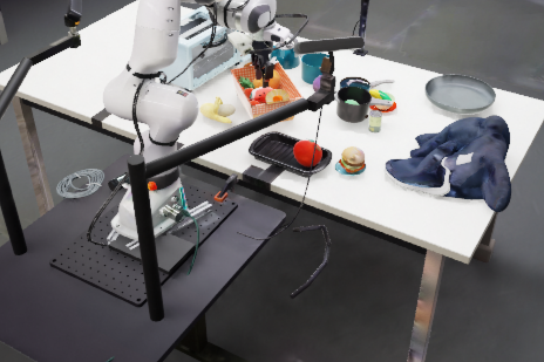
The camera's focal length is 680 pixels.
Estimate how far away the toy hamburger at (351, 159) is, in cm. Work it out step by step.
True span ≈ 7.9 cm
Edges: (351, 146), (351, 173)
Span in the image = 173 - 146 = 27 px
Distance from the camera = focal length × true span / span in the image = 680 × 7.9 / 27 = 199.0 cm
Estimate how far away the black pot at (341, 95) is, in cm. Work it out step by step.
True span ≈ 18.6 cm
Edges: (336, 104), (392, 104)
Span in the image = 392 - 336 = 56 px
Distance from the camera = focal length × true span / span in the image = 680 × 18.6 / 56 = 225.9 cm
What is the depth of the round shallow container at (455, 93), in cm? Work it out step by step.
True span ≈ 24.8 cm
Edges: (424, 90), (495, 98)
Span in the image = √((495 - 424)² + (98 - 90)²) = 71 px
Distance from the camera = focal length × true span / span in the image = 680 × 24.8 / 71 = 237.5 cm
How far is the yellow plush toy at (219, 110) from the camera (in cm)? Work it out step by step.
True span ≈ 9.5 cm
Edges: (205, 103), (230, 115)
Span in the image = √((230 - 205)² + (115 - 103)²) = 28 px
Distance from the camera = focal length × true span / span in the image = 680 × 9.5 / 28 = 230.7 cm
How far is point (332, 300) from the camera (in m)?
2.67
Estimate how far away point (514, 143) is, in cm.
221.7
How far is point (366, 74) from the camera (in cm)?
259.0
